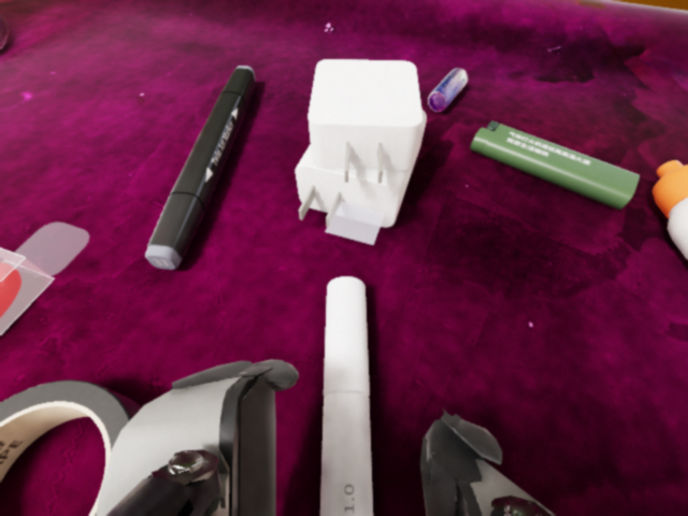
Operator: Figure out whether the green lighter near (595, 180) or the white paint marker near (340, 423) is nearer the camera.
Robot: the white paint marker
Operator: Looking at this photo, what's the depth of the white charger near (371, 92)?
Robot: approximately 14.1 cm
Operator: nearer the camera? the black marker near (231, 110) or the clear box near (24, 274)
Robot: the clear box
Operator: how far away is the spot at pixel (327, 496) from the camera in this shot
Robot: approximately 9.7 cm
Operator: Which one is closer up, the spot at pixel (453, 454) or the spot at pixel (568, 169)?
Robot: the spot at pixel (453, 454)
Operator: Is the separation between the spot at pixel (288, 369) and the camera under 6 cm? (Y/N)
Robot: N
Operator: Which sits further from the lens, the spot at pixel (359, 185) or the spot at pixel (347, 420)?
Robot: the spot at pixel (359, 185)
Operator: Checking: how far is the spot at pixel (56, 420) from my camera right now?
Robot: approximately 11.6 cm
